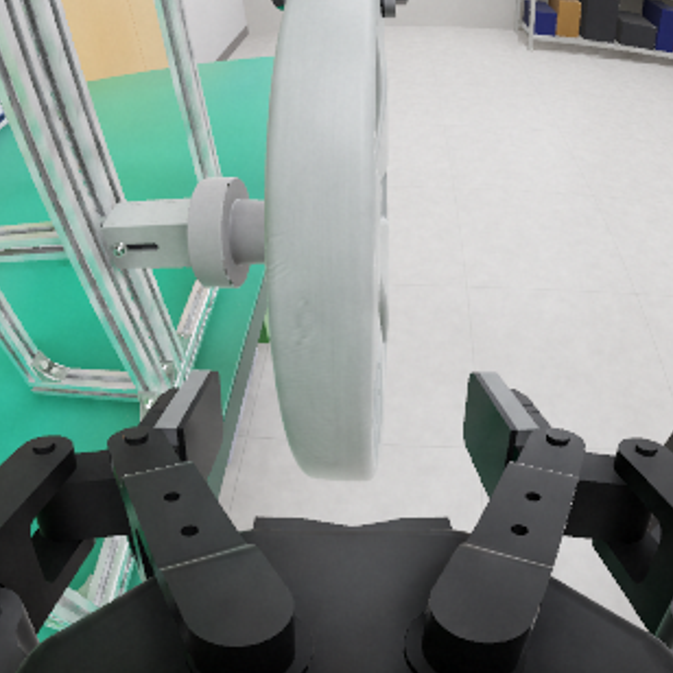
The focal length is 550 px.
Please tell me the depth of the gray wheel at pixel (324, 234) as seen from the camera. Tell me briefly.

Approximately 6.7 in.

How far off is the spot at pixel (394, 291) from whoever took this picture? Tell me briefly.

Depth: 68.3 in.

Quick one: depth of the spot at pixel (164, 189)? Answer in a sentence.

I'd estimate 27.9 in.

